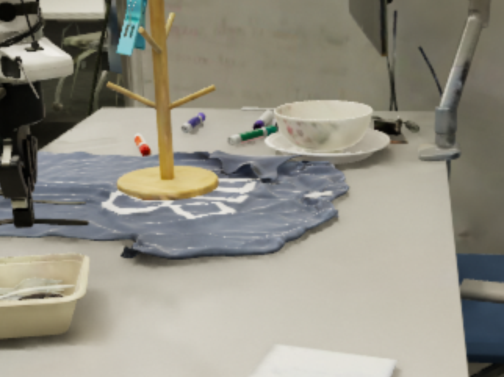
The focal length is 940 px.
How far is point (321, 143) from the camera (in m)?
1.636
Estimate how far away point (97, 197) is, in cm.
147.3
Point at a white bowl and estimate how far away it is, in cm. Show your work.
Position in the image: (312, 136)
Opposite edges: (279, 126), (367, 126)
Size in pixels = 367 − 279 = 88 px
Physical size ≈ 15.6 cm
Distance = focal length × physical size ÷ size in pixels = 940 × 15.6 ÷ 88 = 166.6 cm
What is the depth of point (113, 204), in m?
1.437
